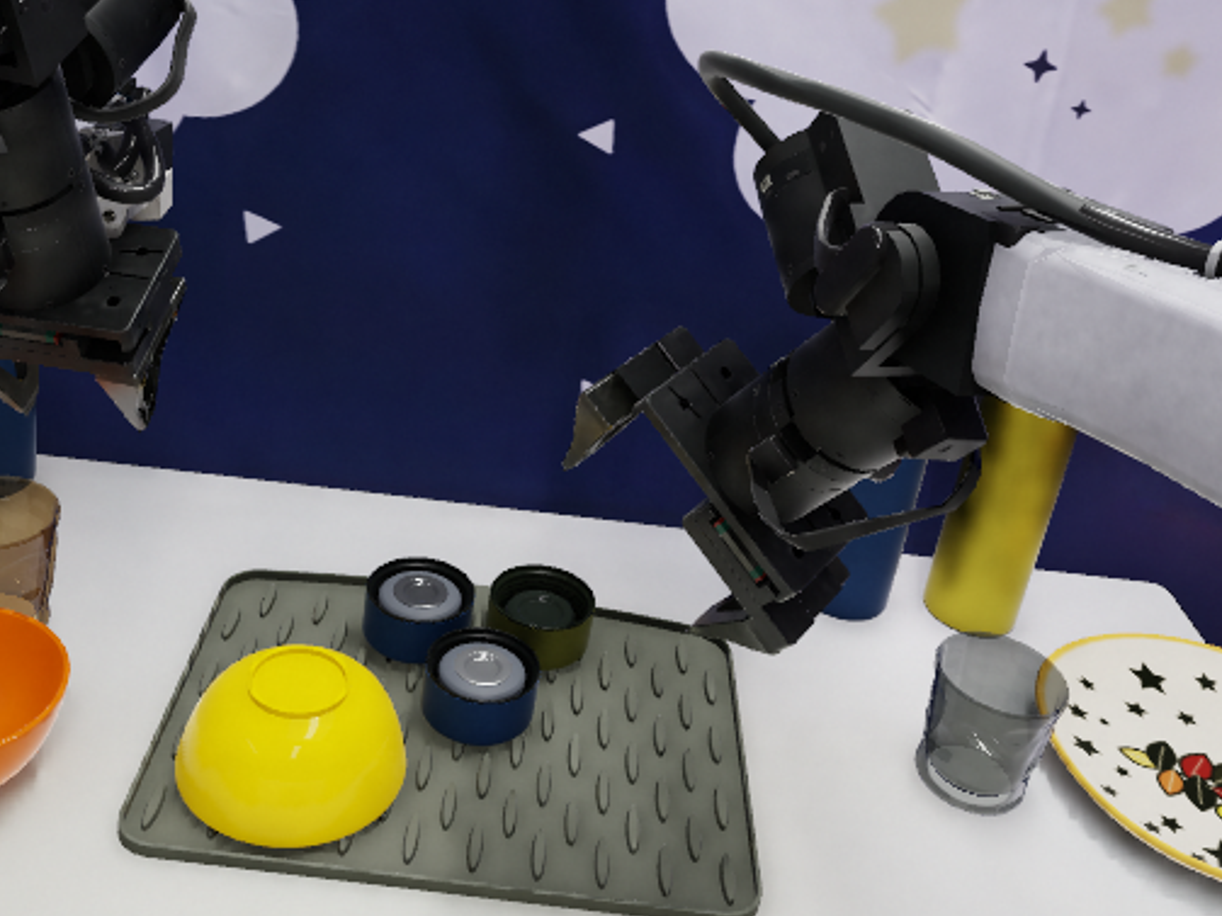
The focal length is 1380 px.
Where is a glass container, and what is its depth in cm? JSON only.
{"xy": [975, 751], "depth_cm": 75.6}
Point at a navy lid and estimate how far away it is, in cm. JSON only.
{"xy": [465, 664], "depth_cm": 77.2}
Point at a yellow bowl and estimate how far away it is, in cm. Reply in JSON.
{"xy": [266, 769], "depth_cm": 66.8}
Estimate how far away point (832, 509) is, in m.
0.591
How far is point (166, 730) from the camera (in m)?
0.738
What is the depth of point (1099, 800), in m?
0.761
